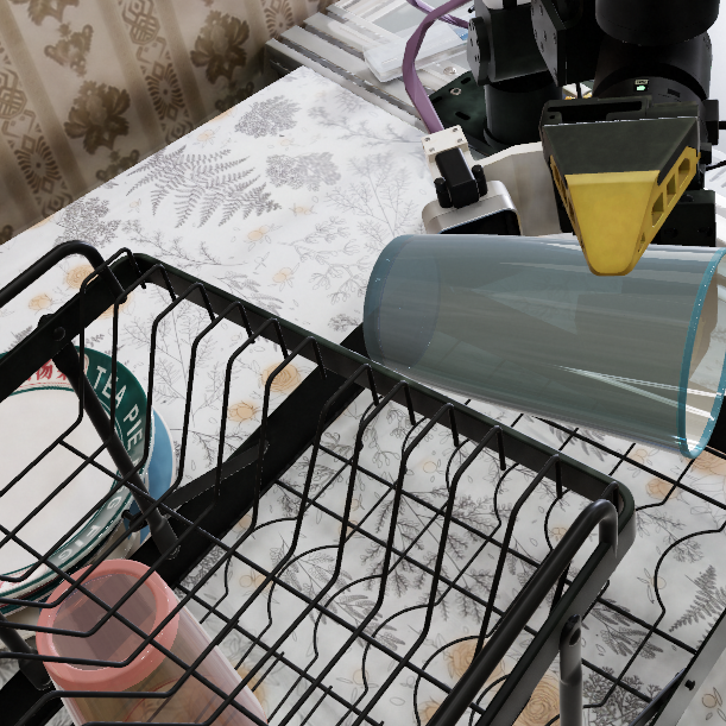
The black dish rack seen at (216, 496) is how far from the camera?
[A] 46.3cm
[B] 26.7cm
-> A
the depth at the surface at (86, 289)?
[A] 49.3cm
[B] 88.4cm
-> A
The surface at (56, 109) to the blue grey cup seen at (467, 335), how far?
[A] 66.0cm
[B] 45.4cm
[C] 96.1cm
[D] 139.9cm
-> A
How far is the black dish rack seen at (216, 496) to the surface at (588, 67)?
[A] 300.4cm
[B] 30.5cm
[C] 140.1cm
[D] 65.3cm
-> B
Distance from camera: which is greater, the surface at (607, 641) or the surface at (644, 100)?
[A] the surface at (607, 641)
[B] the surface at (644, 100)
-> A
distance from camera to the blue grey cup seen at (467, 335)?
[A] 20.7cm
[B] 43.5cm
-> B
